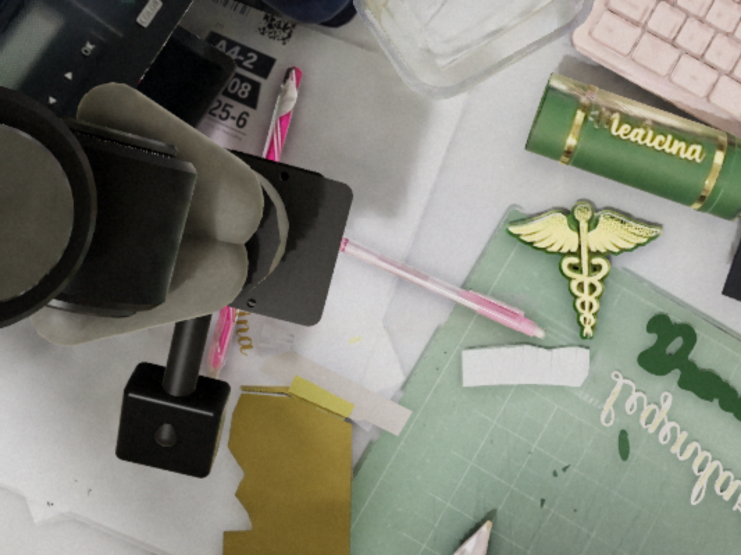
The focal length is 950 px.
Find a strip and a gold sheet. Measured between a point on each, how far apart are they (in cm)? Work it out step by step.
Strip: pixel (317, 379), depth ~ 52.0 cm
Gold sheet: pixel (307, 487), depth ~ 51.2 cm
Difference across the image ~ 5.8 cm
Depth difference = 52.0 - 51.2 = 0.8 cm
Distance = sqrt(difference across the image**2 + depth difference**2) = sqrt(5.8**2 + 0.8**2) = 5.9 cm
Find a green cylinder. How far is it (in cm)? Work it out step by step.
Pixel: (720, 164)
Edge pixels: (634, 187), (661, 109)
Size in the image = sqrt((661 - 634)**2 + (187 - 109)**2) = 83 px
Actual size ~ 4.4 cm
Depth = focal length * actual size / size in the image = 950 * 4.4 / 83 = 50.4 cm
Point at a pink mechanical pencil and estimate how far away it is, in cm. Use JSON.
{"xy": [483, 302], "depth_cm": 52.3}
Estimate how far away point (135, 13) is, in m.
0.41
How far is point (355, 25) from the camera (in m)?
0.55
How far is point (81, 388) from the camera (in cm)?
51.5
